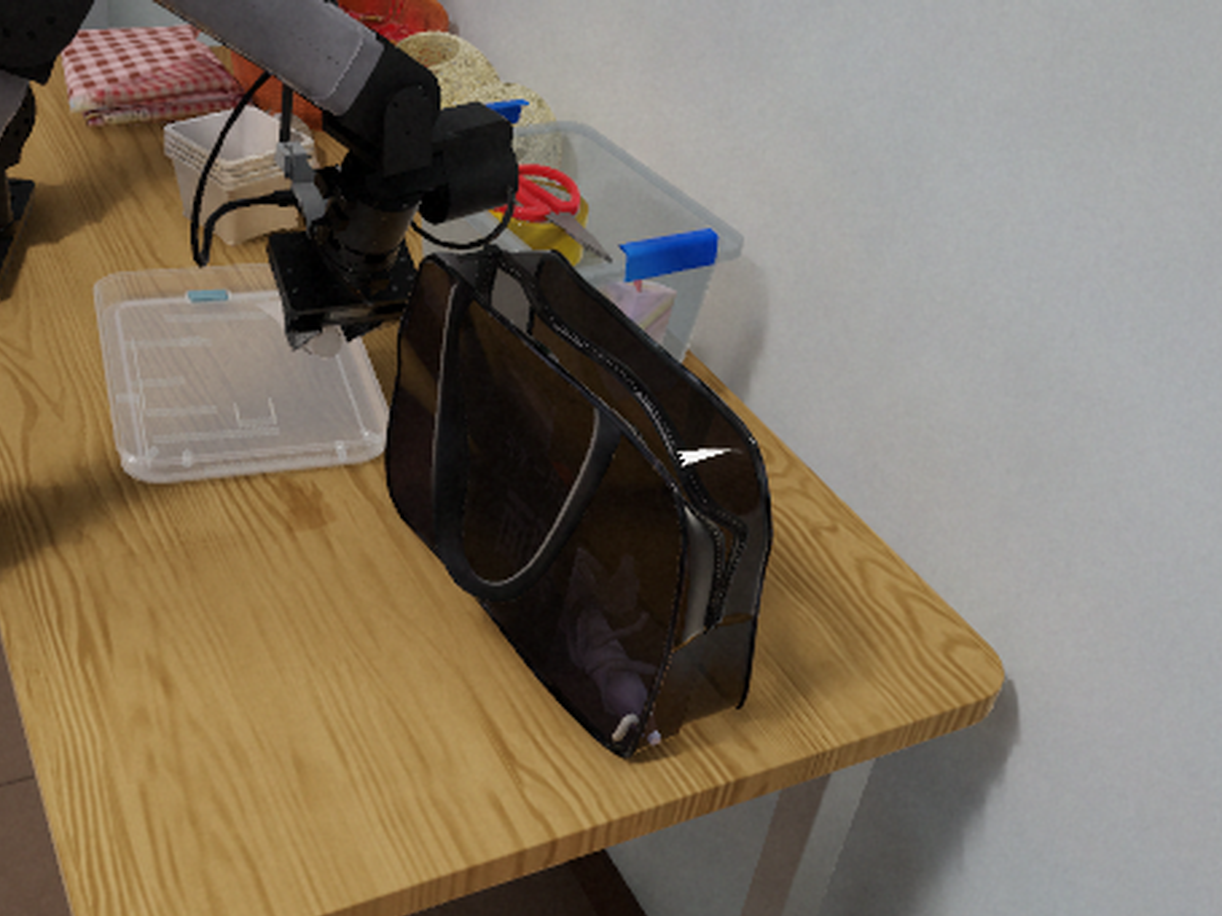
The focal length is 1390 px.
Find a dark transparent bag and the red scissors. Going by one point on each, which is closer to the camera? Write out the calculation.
Dark transparent bag: pixel (584, 466), depth ~ 75.9 cm
Red scissors: pixel (543, 202), depth ~ 113.3 cm
Compare the depths: 75.9 < 113.3
Closer to the camera: dark transparent bag
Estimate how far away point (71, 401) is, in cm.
103.2
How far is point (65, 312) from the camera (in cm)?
113.2
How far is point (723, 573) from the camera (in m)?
0.739
